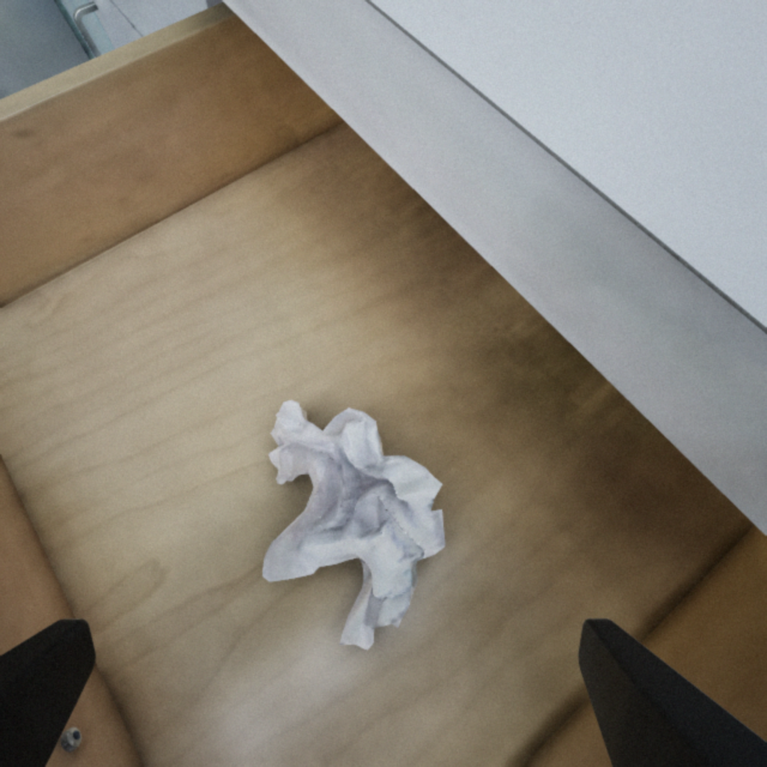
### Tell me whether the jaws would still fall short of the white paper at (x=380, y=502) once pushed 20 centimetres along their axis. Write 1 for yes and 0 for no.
0

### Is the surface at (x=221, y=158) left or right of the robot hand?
left

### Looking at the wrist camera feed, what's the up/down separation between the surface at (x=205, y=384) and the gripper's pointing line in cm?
up by 0.2 centimetres

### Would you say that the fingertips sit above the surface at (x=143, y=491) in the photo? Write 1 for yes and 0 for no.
0

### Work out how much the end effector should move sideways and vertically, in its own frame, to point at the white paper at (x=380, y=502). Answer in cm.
right by 0.7 centimetres / down by 2.7 centimetres

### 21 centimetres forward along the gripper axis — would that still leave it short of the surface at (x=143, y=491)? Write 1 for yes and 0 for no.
0

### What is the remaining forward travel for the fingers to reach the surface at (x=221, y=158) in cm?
approximately 22.6 centimetres

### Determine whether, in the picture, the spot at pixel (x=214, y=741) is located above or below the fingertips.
below

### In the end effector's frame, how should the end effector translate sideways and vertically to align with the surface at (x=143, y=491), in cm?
left by 11.0 centimetres / down by 4.4 centimetres

